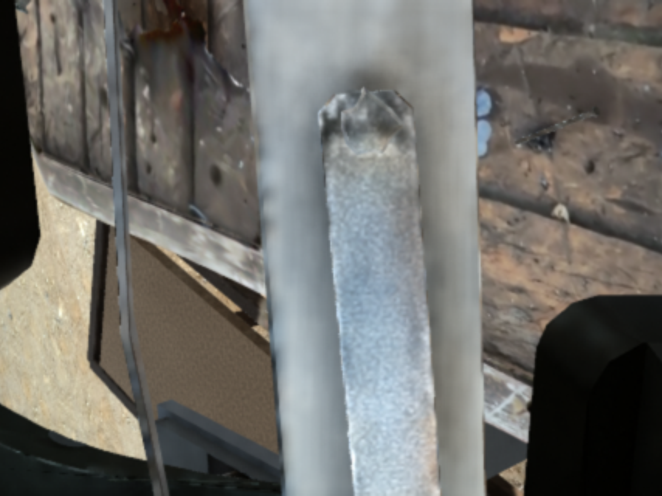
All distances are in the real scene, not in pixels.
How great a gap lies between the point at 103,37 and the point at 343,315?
55.7 cm

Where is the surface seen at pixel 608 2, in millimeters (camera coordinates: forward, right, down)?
(359, 105, -93)

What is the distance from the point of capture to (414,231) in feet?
0.483

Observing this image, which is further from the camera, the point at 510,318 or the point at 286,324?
the point at 510,318

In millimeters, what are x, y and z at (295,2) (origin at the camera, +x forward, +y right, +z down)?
(162, -6, -42)

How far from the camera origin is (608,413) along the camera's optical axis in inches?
1.05

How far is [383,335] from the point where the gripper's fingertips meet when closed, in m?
0.036

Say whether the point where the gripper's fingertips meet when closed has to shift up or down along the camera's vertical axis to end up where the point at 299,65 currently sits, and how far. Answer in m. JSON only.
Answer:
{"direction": "up", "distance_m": 0.041}

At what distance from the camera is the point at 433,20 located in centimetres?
16.2

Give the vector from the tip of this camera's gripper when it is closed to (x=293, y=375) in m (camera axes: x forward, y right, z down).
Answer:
(0.062, -0.005, 0.014)

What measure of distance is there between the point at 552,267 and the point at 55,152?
47.7 centimetres

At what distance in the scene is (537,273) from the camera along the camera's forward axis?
1.341 feet

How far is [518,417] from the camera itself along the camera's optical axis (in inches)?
17.02

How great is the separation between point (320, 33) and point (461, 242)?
45 millimetres

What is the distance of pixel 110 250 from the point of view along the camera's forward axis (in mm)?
1331

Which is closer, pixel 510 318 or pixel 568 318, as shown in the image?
pixel 568 318

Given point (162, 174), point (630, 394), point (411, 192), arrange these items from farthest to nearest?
point (162, 174), point (411, 192), point (630, 394)

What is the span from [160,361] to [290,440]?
1129 mm

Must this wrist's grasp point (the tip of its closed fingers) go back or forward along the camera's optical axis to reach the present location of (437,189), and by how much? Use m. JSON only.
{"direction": "forward", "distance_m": 0.053}

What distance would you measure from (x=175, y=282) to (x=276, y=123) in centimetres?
106.4

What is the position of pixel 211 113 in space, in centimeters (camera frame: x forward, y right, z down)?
(57.7, -7.3, -8.2)

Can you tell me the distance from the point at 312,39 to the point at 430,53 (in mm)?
20

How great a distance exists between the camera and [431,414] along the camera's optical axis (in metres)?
0.154

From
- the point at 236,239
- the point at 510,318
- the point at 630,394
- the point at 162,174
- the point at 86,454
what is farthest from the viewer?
the point at 162,174

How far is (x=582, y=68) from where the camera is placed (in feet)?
1.225

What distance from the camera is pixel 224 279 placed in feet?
3.702

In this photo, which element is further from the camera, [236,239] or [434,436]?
[236,239]
